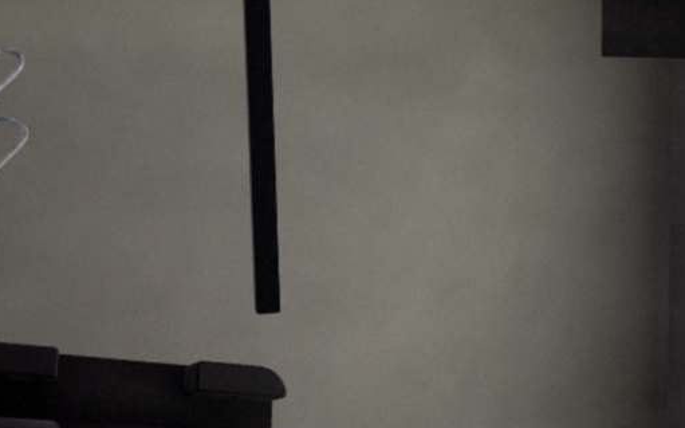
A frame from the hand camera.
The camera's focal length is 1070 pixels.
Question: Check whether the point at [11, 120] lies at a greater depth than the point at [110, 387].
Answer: yes

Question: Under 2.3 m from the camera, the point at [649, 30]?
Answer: yes

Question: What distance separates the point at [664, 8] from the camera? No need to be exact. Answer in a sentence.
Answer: The depth is 1.3 m.

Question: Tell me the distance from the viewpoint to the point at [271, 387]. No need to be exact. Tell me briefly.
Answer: 0.2 m.

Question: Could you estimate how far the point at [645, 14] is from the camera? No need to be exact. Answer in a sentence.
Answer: The point at [645, 14] sits about 1.4 m away.

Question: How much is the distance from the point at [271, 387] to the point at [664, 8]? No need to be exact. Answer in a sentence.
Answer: I get 1.2 m.

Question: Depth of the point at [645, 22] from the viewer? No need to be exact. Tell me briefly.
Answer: Looks like 1.4 m.

